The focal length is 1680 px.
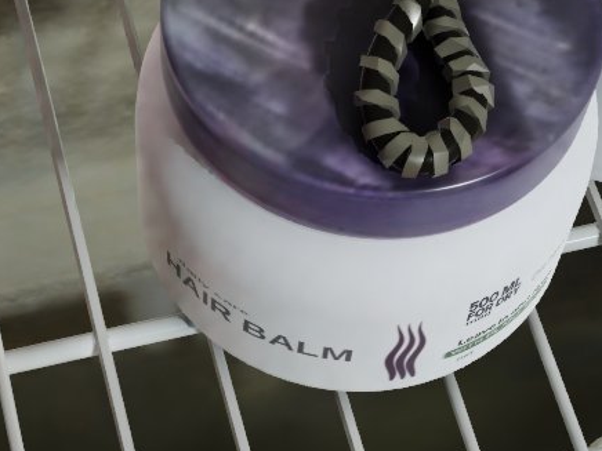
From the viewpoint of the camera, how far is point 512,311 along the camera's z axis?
0.375 meters

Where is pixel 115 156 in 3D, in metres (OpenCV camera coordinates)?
(-0.093, -0.035, 0.840)

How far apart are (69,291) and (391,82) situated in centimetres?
65.6

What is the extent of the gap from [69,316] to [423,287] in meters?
0.659

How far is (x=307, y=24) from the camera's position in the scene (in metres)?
0.333

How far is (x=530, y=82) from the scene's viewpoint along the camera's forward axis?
329 millimetres

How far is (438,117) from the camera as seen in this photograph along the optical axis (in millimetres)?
324

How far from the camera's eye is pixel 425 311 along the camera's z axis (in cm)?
35.0

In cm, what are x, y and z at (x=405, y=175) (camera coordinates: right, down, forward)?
(1.9, -0.9, 31.3)

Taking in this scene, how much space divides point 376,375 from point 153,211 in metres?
0.062

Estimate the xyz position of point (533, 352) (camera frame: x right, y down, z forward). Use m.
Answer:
(0.169, 0.092, 1.227)

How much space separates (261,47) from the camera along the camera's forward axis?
1.084ft

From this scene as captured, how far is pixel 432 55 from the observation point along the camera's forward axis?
33.1cm

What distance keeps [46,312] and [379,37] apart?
0.672 metres

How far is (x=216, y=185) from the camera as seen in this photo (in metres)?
0.342

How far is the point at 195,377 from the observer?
1.106 meters
